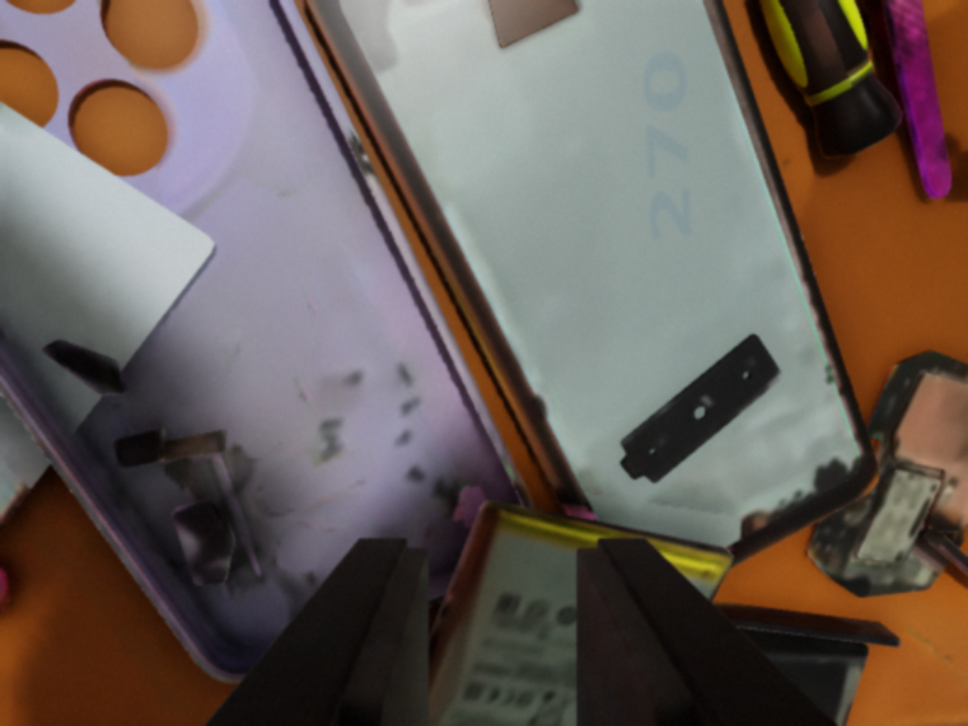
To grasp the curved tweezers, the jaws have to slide right.
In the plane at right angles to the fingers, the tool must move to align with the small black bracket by 5.4 centimeters right and 3.1 centimeters up.
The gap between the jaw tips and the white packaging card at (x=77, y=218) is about 11.6 centimeters.
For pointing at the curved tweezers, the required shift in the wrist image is up.
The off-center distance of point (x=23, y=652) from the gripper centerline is 11.3 centimeters left.
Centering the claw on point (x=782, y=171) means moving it 7.2 centimeters right and 8.5 centimeters up.
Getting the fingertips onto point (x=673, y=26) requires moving 3.9 centimeters right, 11.0 centimeters up and 4.9 centimeters forward.
